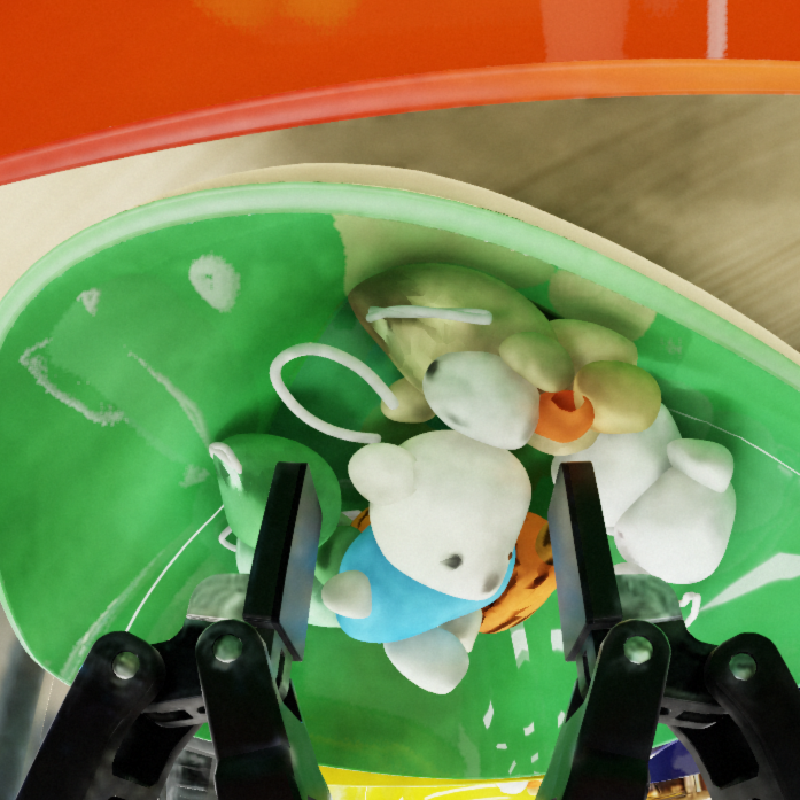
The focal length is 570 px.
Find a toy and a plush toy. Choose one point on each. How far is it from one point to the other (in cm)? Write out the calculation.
Toy: at (455, 566), depth ≈ 11.5 cm
Plush toy: at (531, 370), depth ≈ 10.6 cm
Offset across the image ≈ 4.5 cm
Depth offset = 11.5 − 10.6 = 0.9 cm
Total distance = √(offset across the image² + depth offset²) = √(4.5² + 0.9²) = 4.6 cm
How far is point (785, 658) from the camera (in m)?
0.12
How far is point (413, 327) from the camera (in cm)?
12.3
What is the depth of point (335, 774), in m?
0.20
